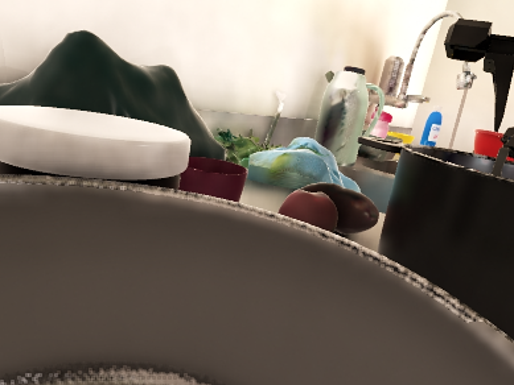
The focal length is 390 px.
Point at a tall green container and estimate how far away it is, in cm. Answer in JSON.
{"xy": [350, 99], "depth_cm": 89.5}
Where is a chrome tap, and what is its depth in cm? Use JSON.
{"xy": [389, 88], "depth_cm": 127.2}
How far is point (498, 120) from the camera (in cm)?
40.8
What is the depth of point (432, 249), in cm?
29.0
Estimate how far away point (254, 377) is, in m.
0.172
